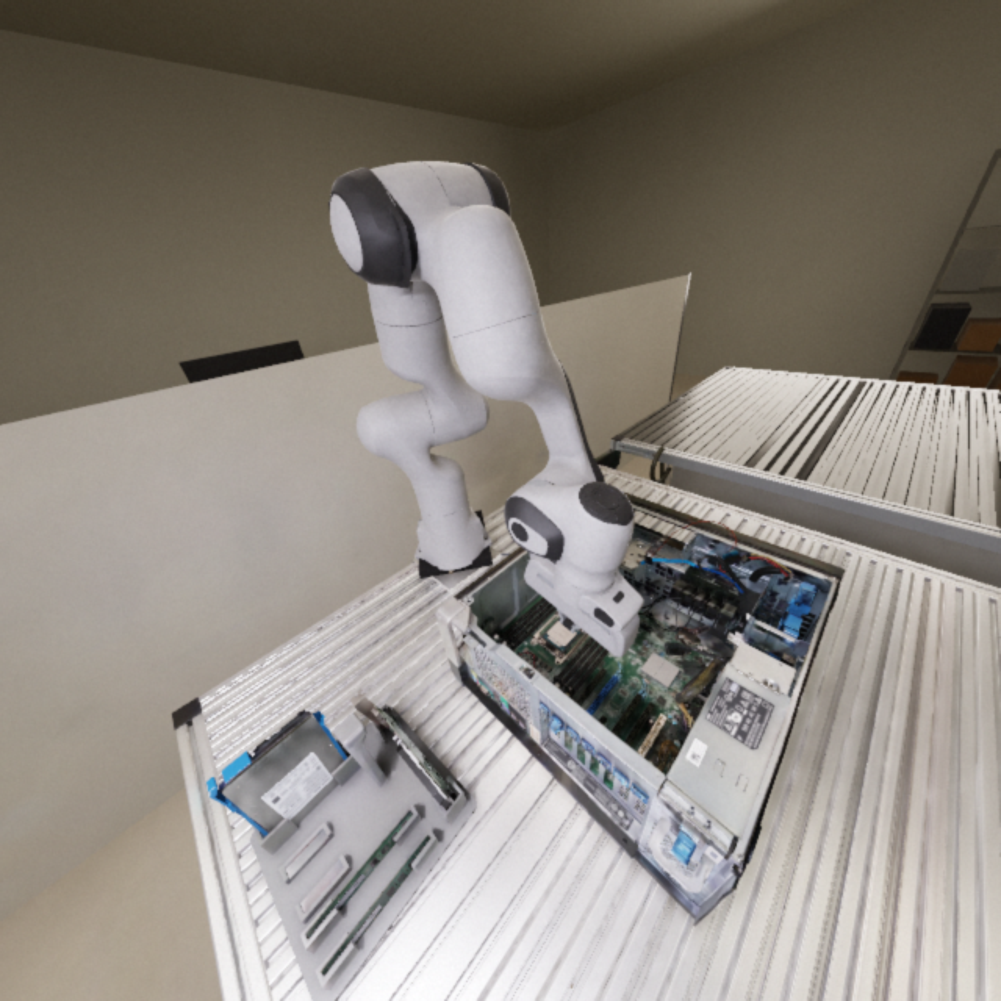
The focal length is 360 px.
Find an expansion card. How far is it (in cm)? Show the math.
Location: (421, 770)
Opposite edges: (358, 694), (451, 802)
Size in pixels = √((451 − 358)² + (802 − 694)²) = 143 px
Actual size ≈ 17.6 cm
Distance from the camera = focal length × actual size ÷ size in pixels = 360 × 17.6 ÷ 143 = 44.3 cm
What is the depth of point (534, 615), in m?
0.703
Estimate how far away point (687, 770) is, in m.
0.354
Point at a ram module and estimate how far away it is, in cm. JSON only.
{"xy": [383, 900], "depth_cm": 40.2}
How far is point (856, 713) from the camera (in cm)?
53.0
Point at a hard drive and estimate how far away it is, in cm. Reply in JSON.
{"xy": [305, 773], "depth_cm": 46.0}
